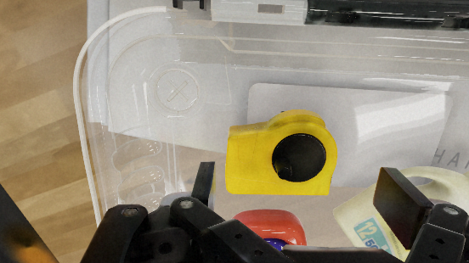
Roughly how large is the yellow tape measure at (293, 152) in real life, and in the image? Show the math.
Physical span ≈ 6.1 cm
Opposite edges: (227, 152), (337, 152)
Apparent span = 337 - 227 = 110 px
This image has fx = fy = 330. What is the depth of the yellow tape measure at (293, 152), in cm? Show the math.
Distance = focal length · physical span / apparent span = 330 · 6.1 / 110 = 18.3 cm
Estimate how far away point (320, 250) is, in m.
0.101
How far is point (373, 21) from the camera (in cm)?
14.0
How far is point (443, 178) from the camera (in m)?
0.195
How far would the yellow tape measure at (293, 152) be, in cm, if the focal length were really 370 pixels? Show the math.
Distance = focal length · physical span / apparent span = 370 · 6.1 / 110 = 20.5 cm
